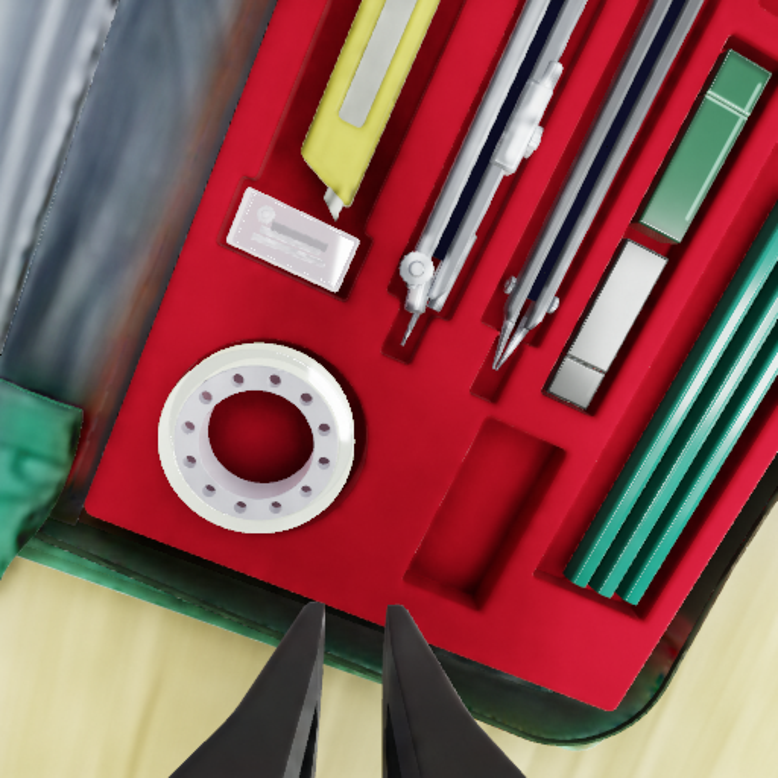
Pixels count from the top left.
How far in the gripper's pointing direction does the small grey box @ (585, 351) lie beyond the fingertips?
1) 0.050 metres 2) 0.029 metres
1
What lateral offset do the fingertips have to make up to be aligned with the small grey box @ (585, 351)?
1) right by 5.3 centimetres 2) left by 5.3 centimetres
1
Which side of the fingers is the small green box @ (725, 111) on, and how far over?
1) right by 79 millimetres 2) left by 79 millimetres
1
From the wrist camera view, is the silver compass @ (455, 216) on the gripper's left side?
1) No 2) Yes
1
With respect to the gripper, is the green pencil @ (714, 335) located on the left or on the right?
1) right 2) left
1
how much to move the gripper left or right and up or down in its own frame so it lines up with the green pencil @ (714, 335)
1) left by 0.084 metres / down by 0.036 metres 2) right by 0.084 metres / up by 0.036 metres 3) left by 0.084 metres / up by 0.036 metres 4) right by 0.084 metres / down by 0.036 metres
2
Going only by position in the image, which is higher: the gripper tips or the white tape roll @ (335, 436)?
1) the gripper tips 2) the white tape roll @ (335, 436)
2
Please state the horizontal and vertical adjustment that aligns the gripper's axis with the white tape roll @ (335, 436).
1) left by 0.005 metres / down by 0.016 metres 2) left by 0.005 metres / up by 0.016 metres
2
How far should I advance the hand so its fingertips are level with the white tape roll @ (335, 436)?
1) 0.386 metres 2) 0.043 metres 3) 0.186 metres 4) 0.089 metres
2
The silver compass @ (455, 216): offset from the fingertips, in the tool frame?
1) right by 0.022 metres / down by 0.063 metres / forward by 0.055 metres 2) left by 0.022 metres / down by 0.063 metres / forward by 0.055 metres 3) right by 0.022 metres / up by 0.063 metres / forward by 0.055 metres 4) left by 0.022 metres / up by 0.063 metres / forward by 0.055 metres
3
